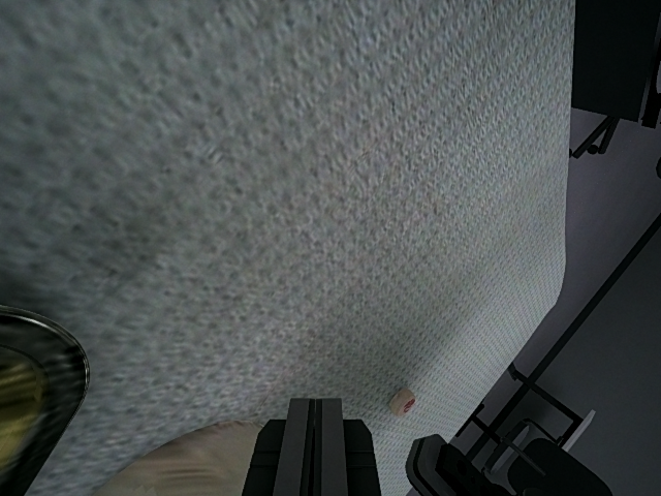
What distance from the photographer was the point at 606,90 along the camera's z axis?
1.253 feet

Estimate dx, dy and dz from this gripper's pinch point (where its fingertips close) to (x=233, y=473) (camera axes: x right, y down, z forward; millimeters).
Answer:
(-43, 58, 86)

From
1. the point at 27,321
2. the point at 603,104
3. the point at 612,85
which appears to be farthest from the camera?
the point at 603,104

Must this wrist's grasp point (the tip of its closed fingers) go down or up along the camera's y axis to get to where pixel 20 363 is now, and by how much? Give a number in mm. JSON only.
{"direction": "up", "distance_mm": 18}

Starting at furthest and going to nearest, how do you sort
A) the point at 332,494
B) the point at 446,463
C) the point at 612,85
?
the point at 612,85, the point at 446,463, the point at 332,494

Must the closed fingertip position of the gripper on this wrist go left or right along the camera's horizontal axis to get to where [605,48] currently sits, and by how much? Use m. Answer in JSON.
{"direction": "right", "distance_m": 0.256}

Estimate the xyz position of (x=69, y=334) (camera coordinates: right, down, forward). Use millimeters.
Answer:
(-75, 25, 109)

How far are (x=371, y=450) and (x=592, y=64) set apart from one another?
0.437 meters

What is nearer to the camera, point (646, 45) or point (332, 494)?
point (332, 494)

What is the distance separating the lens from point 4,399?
11.4 centimetres

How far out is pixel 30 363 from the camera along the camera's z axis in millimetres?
108

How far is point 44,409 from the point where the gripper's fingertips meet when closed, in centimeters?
8.4

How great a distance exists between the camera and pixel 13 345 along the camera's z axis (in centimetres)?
10.1

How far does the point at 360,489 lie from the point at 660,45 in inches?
16.95

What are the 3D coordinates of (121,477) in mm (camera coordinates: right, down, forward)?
(-95, 105, 173)

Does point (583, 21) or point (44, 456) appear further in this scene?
point (583, 21)

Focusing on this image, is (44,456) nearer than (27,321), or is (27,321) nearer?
(27,321)

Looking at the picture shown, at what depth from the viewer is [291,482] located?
0.075m

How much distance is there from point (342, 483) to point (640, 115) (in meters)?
0.471

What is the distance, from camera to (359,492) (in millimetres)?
77

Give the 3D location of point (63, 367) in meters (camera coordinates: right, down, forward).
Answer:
(-0.079, 0.035, 0.112)

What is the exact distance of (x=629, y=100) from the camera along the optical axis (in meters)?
0.374

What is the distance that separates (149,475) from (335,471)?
0.141 metres

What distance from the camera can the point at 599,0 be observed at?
319 millimetres

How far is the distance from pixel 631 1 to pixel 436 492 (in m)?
0.385

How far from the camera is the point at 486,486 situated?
0.182m

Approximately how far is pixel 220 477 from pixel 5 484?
8.6 centimetres
